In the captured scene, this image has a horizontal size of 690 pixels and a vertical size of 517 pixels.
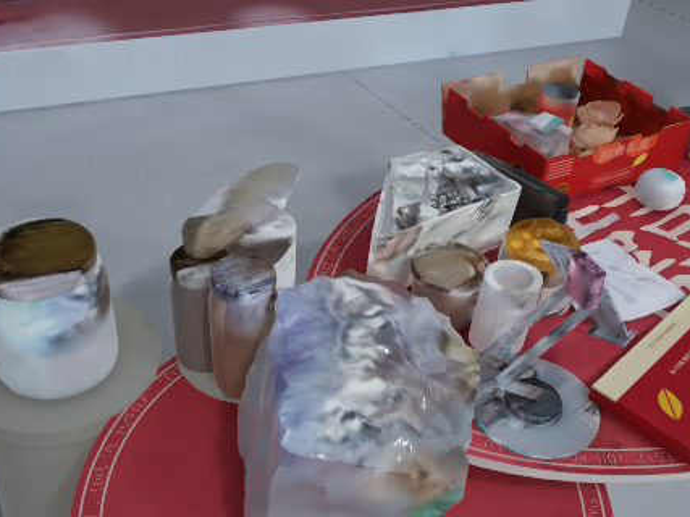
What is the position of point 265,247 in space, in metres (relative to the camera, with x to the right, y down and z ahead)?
(-0.097, -0.013, 0.978)

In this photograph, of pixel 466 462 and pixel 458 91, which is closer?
pixel 466 462

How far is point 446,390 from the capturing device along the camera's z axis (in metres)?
0.831

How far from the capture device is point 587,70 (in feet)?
4.826

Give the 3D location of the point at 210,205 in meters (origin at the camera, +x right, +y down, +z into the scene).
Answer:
(-0.173, -0.068, 1.030)

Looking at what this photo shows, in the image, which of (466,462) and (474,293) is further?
(474,293)

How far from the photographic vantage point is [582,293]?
741mm

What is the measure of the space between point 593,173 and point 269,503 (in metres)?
0.765

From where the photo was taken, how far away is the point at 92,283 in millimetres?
919

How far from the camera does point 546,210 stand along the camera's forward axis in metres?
1.113

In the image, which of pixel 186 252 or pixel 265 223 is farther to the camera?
pixel 265 223

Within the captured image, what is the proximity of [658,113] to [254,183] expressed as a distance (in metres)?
0.724

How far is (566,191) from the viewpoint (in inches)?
48.87

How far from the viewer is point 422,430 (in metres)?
0.796

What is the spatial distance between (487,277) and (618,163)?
0.461m

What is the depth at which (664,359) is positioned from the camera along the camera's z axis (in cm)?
94.5

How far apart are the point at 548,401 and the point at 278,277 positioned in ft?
1.185
